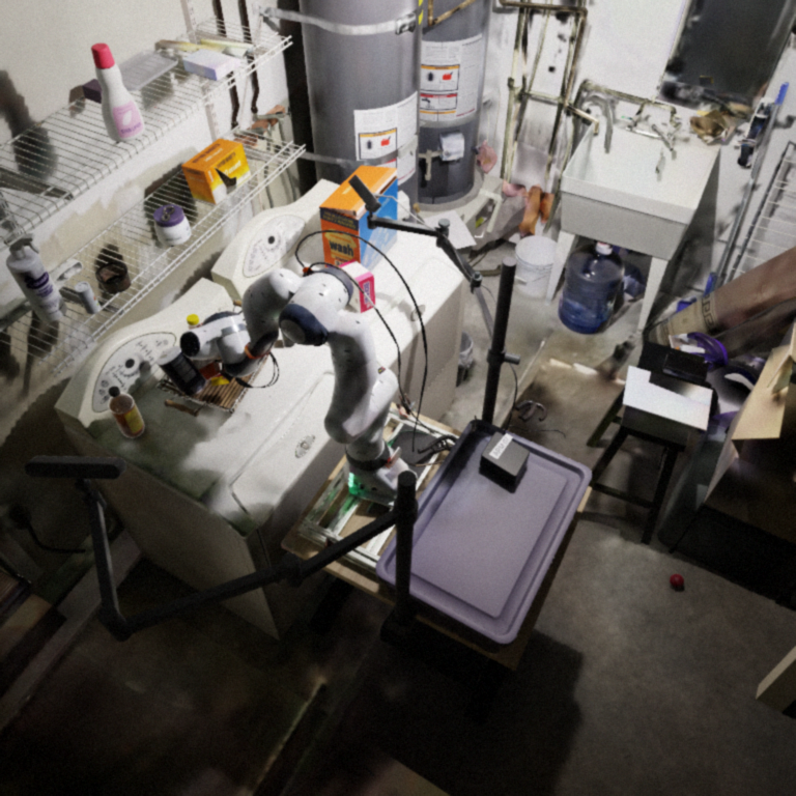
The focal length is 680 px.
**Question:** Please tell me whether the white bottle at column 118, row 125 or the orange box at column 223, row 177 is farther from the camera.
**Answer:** the orange box

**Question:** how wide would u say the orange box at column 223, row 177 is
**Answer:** 0.22 m

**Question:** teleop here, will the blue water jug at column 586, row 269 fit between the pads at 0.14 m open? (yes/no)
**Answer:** no

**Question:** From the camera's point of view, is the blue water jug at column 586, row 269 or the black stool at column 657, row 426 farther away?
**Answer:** the blue water jug

